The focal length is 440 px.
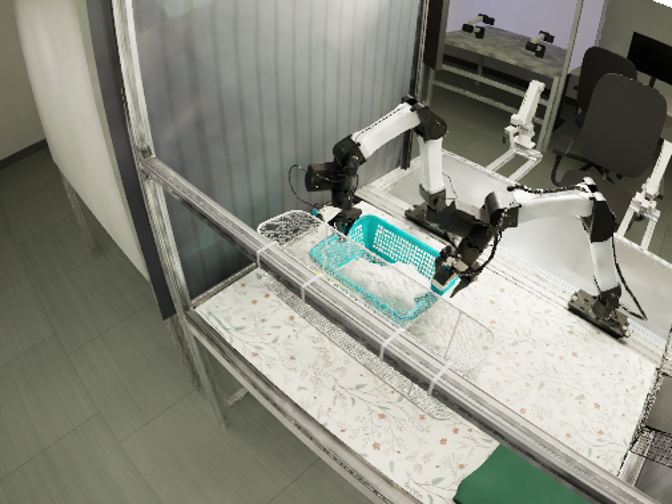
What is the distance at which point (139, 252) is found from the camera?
4.060ft

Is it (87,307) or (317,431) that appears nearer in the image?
(317,431)

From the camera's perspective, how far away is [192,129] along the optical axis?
37.53 inches

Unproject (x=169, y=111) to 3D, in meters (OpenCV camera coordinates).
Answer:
(-0.364, -0.306, 0.884)

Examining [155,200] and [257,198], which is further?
[257,198]

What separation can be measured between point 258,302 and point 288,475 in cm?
78.9

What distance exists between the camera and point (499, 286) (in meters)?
1.24

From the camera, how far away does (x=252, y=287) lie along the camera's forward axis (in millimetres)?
1223

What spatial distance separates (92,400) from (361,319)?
172.2cm

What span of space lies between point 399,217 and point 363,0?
716 millimetres

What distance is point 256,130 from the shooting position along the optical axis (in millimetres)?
1095

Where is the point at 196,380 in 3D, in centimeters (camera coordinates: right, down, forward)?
(-59.6, 54.7, 176.2)

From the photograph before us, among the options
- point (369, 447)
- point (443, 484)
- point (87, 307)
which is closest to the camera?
point (443, 484)

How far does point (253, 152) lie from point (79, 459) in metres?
1.46

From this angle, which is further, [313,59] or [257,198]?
[257,198]

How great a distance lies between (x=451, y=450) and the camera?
862mm

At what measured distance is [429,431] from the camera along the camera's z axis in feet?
2.95

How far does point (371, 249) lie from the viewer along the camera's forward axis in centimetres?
134.3

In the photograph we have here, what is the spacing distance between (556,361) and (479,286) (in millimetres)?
320

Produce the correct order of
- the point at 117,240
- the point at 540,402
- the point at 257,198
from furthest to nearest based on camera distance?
the point at 117,240
the point at 257,198
the point at 540,402

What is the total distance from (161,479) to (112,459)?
241 millimetres

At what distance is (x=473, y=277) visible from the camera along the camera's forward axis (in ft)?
3.19

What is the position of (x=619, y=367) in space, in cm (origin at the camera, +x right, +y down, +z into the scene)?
(76.6, 31.6, 99.8)
